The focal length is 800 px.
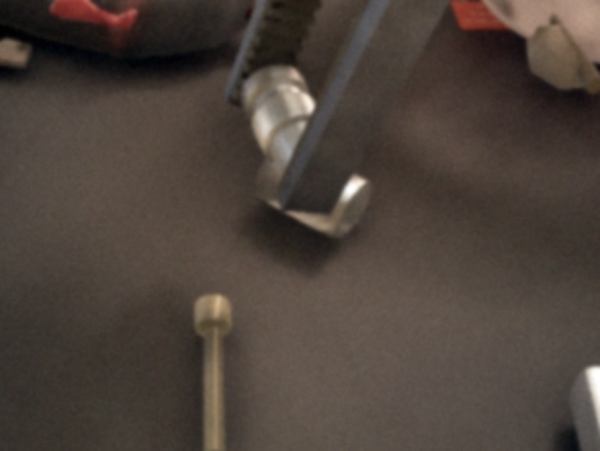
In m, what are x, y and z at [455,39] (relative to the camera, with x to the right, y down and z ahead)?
(0.059, -0.071, 0.305)

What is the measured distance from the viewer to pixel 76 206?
0.767ft

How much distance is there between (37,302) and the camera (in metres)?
0.21

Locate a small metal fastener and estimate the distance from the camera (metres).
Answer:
[213, 335], 0.197 metres

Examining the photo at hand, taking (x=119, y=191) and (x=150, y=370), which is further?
(x=119, y=191)

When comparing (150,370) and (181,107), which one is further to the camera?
(181,107)

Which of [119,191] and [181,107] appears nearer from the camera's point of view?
[119,191]

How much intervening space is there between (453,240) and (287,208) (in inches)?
3.03

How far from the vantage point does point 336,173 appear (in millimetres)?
171

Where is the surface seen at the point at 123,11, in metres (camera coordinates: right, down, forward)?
(-0.059, -0.072, 0.262)

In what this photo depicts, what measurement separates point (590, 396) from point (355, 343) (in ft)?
0.18

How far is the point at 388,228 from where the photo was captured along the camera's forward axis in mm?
236

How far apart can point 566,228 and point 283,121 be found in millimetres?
104

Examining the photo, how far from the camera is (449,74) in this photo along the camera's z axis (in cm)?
28.9

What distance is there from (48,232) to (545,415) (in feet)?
0.46

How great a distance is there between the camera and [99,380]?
0.20 metres

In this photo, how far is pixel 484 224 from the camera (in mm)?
239

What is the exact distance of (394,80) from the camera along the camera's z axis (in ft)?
0.52
